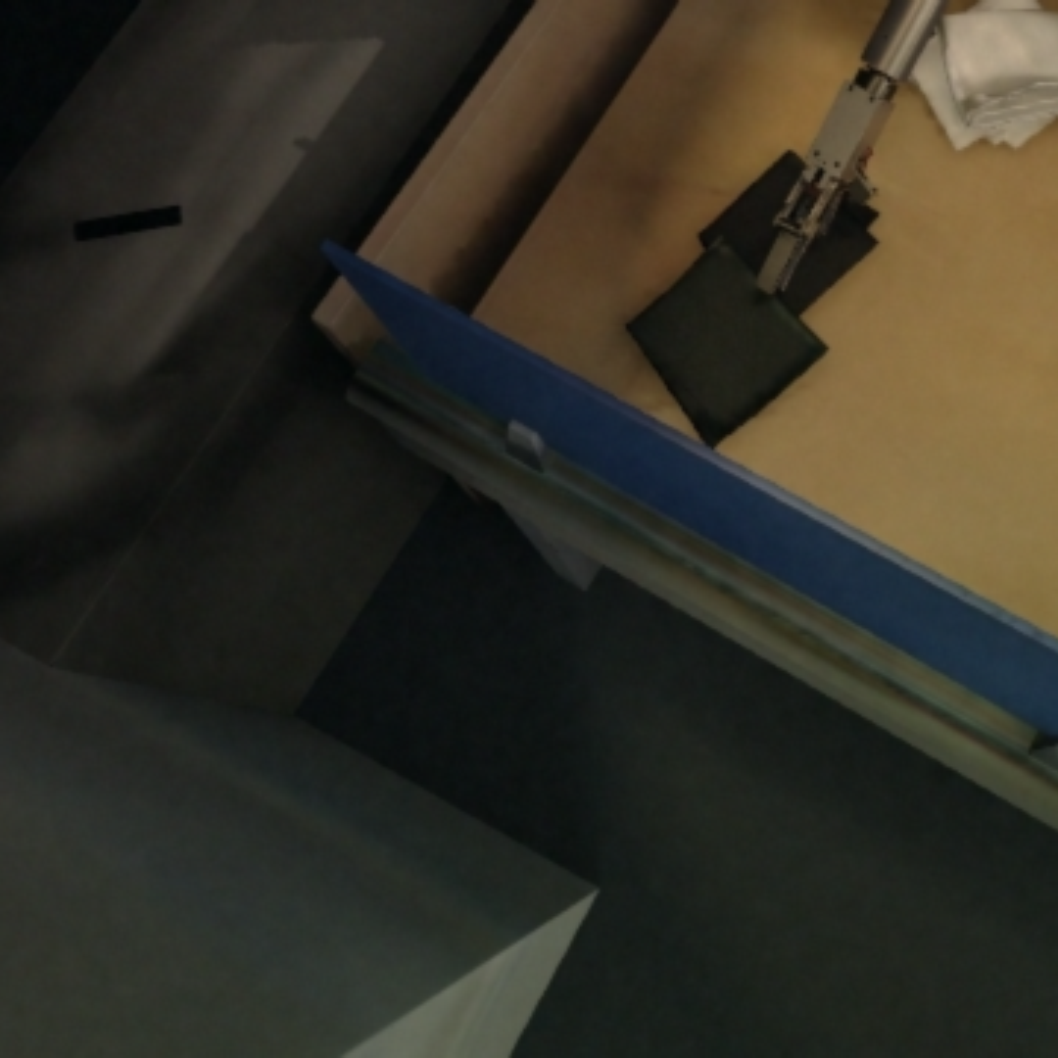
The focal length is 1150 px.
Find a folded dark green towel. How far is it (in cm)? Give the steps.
Location: (721, 386)
Opposite edges: (668, 288), (771, 402)
Size in pixels = √((771 − 668)² + (402 − 288)²) = 154 px
Physical size ≈ 17.3 cm
Depth = focal length × physical size / size in pixels = 1150 × 17.3 / 154 = 129.2 cm
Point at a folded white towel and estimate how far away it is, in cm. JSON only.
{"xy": [1041, 72], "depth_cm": 127.4}
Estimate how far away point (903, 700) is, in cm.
111.9
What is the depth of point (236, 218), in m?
1.375
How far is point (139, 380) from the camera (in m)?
1.337
